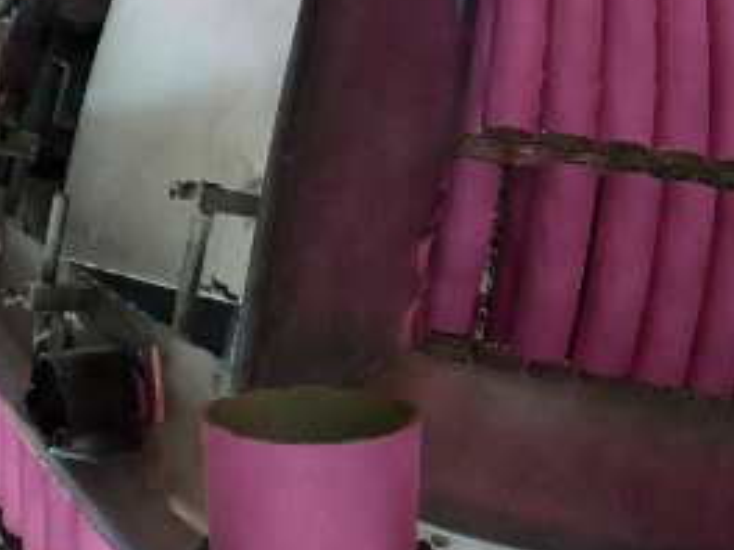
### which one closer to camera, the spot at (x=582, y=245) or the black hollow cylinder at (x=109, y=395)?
The black hollow cylinder at (x=109, y=395)

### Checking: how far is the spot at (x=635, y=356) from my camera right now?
38.4 centimeters

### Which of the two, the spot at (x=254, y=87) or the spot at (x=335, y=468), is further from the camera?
The spot at (x=254, y=87)

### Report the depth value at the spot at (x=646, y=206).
36.6 centimeters

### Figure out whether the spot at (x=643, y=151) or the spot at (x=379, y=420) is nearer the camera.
The spot at (x=379, y=420)

